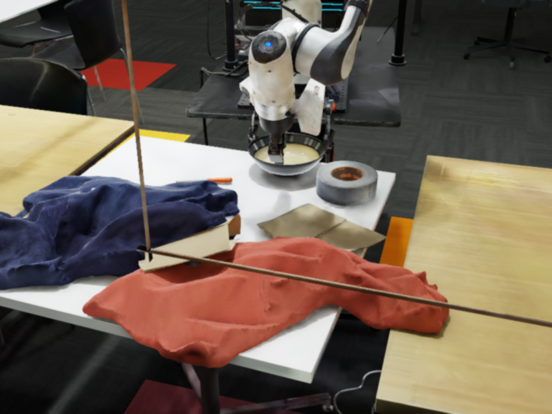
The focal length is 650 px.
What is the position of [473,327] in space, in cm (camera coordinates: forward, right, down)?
(114.0, 34.5, 21.1)

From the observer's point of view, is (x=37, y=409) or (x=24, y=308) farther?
(x=37, y=409)

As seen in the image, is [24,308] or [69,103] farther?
[69,103]

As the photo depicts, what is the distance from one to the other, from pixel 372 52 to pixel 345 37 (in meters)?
1.087

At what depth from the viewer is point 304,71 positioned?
1306 mm

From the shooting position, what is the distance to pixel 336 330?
2231 millimetres

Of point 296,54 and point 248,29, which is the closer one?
point 296,54

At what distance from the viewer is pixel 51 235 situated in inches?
52.31

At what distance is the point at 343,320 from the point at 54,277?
1.263m

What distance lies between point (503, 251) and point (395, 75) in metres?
0.913

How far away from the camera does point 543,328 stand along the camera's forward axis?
1.136m

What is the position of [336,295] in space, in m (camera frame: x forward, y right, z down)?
(1.179, 0.109, 0.161)

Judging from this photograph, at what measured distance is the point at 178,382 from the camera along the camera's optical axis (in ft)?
6.624

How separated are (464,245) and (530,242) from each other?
0.142 metres

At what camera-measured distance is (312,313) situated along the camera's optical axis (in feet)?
3.860

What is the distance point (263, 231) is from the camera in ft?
4.670

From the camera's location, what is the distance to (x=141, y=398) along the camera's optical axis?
6.438 ft
